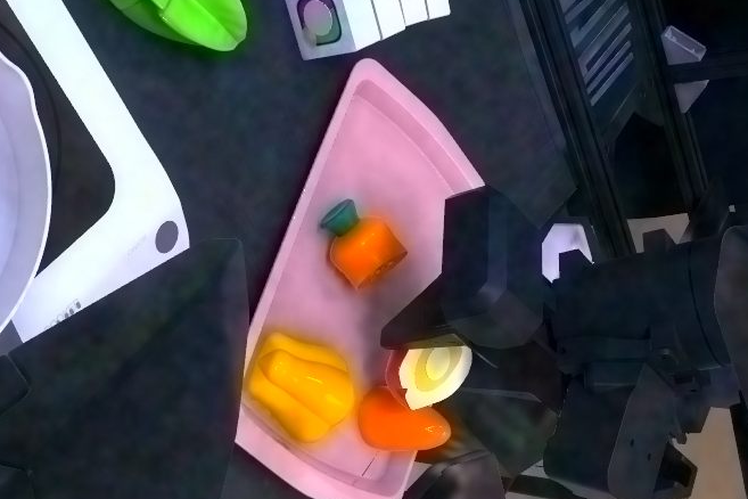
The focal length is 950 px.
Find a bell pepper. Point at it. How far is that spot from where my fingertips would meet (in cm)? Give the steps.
Where the fingertips would meet: pixel (482, 278), depth ≈ 10.6 cm
Bell pepper: pixel (318, 390), depth ≈ 45.6 cm
Forward = object depth - fingertip depth = 45.6 - 10.6 = 35.0 cm
Right of the fingertips ≈ -4.2 cm
Down from the fingertips ≈ 7.0 cm
Total distance = √(forward² + right² + down²) = √(35.0² + (-4.2)² + 7.0²) = 35.9 cm
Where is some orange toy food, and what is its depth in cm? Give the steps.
Location: (377, 247)
Edge pixels: (332, 209), (384, 274)
Apparent size = √((384 - 332)² + (274 - 209)²) = 83 px
Real size ≈ 4.4 cm
Depth = focal length · real size / apparent size = 950 · 4.4 / 83 = 50.4 cm
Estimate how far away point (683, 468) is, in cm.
43.0
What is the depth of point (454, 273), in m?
0.389
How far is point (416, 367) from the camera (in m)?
0.476
